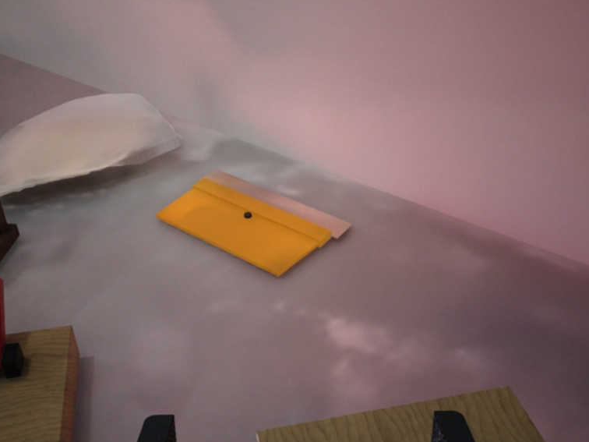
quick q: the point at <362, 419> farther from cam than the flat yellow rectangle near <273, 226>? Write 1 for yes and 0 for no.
0
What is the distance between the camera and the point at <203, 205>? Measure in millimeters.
668 millimeters
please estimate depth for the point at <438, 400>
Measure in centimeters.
30.6 centimeters
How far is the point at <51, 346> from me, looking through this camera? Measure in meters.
0.453 meters
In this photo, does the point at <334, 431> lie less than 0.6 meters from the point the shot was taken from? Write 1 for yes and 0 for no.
1
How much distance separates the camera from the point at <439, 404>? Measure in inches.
12.0 inches
